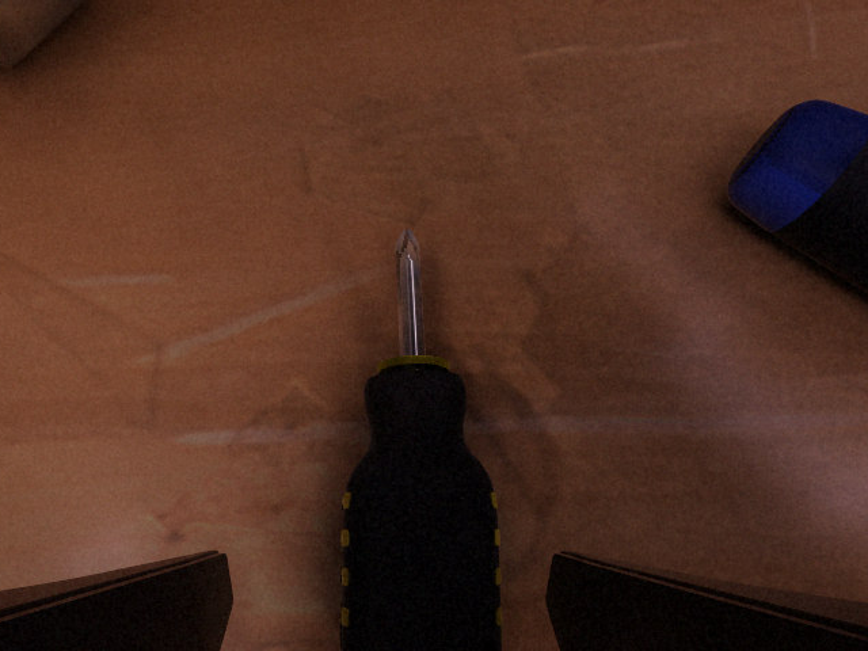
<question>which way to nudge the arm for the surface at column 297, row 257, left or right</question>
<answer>left</answer>
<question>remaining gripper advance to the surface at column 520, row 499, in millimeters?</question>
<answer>35</answer>
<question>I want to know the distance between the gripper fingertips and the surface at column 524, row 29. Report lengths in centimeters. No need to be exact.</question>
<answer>18</answer>
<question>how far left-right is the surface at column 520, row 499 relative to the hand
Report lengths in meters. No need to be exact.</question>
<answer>0.03 to the right</answer>
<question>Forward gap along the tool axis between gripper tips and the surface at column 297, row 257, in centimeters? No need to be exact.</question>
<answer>8</answer>
